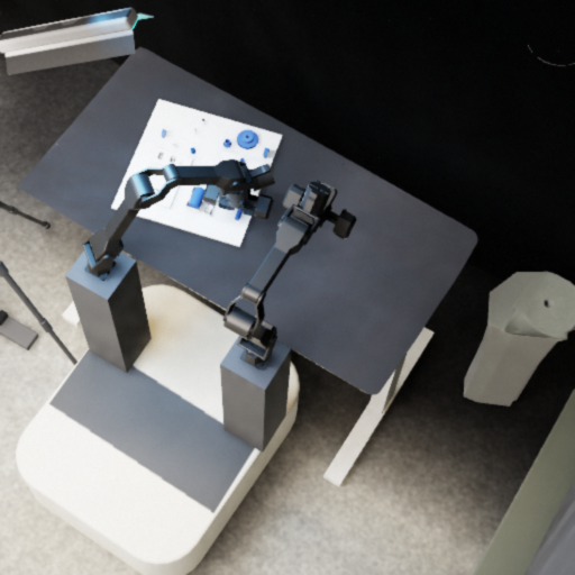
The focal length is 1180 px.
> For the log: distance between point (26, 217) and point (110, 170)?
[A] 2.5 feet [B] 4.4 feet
A
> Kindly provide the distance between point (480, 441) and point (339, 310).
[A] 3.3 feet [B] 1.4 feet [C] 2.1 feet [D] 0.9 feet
A
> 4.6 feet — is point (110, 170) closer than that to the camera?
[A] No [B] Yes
A
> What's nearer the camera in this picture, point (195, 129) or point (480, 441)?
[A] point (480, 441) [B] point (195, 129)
B
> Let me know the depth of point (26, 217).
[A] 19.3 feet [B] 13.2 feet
B
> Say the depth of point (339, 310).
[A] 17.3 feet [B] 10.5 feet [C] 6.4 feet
B
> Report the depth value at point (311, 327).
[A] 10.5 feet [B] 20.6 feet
A
